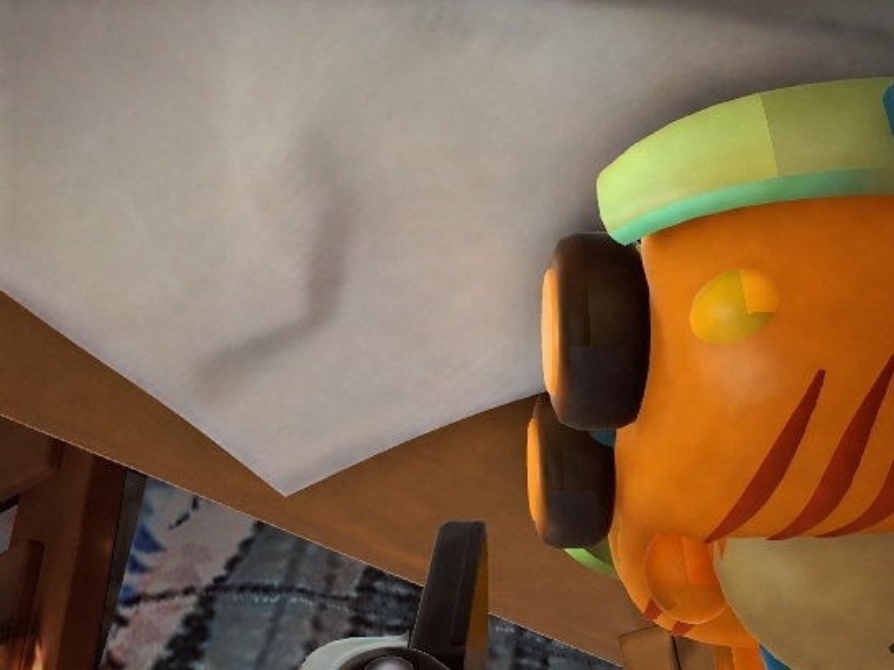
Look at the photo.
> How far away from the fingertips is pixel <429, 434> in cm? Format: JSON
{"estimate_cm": 7.4}
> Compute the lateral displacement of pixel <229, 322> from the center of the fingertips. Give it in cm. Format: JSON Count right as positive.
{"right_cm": -8.4}
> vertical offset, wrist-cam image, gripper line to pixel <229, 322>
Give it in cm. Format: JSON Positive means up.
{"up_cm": 3.2}
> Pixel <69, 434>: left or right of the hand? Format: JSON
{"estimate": "left"}
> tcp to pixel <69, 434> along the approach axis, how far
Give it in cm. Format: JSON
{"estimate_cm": 4.0}
